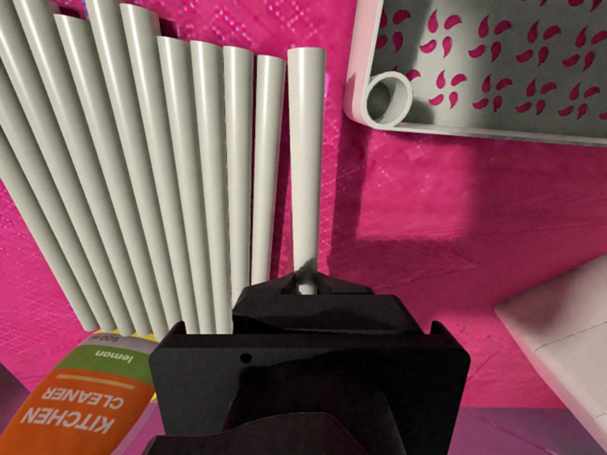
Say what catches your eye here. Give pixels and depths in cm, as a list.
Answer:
- white plastic tube (300, 89): 10.1 cm
- white perforated tray (367, 79): 10.4 cm

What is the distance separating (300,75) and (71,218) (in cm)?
20.8

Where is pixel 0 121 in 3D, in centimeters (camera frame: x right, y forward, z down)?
(-19.3, 14.2, -6.8)

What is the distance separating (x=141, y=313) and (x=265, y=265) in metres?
0.15

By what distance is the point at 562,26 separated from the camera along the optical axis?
13.4cm

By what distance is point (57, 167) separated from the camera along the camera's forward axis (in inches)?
6.17

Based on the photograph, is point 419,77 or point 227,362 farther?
point 419,77

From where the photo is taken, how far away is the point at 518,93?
5.97 inches

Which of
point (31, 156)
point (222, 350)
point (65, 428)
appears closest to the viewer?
point (222, 350)

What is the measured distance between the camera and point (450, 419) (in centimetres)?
7.7

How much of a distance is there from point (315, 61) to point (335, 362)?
0.12 metres

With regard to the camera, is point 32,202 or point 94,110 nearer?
point 94,110

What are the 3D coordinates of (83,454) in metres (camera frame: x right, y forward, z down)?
(-0.178, 0.180, 0.184)

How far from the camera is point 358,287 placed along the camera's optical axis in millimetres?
102

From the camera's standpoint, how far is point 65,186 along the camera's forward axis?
16.4 cm

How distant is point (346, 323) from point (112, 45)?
0.19 metres

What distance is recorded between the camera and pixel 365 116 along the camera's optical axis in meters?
0.11

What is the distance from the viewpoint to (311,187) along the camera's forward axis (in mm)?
124
